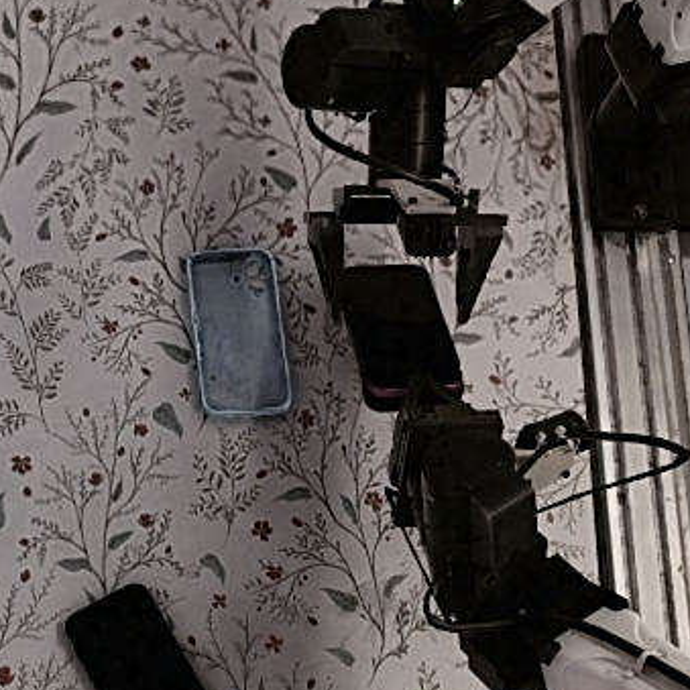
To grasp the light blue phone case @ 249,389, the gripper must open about 8 cm.
